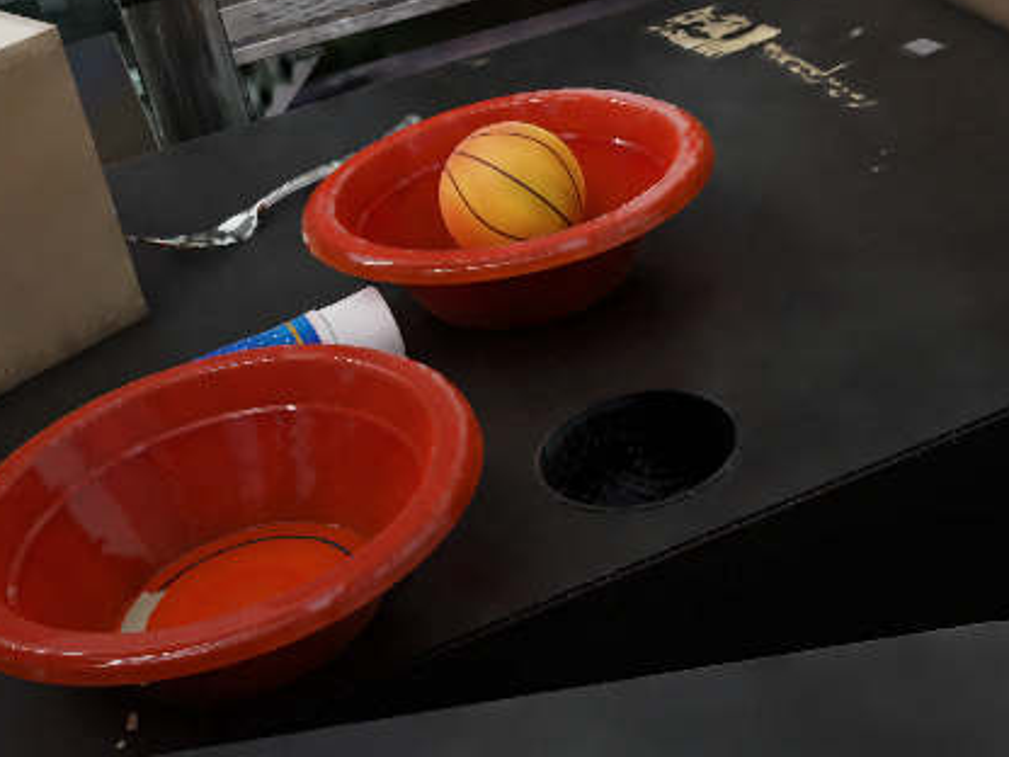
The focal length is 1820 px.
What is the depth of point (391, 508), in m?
0.623
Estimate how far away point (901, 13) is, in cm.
100.6
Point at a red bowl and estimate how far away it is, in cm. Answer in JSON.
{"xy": [612, 146], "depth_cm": 82.0}
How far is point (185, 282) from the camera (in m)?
0.839
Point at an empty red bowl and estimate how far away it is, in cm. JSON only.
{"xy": [209, 457], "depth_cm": 65.1}
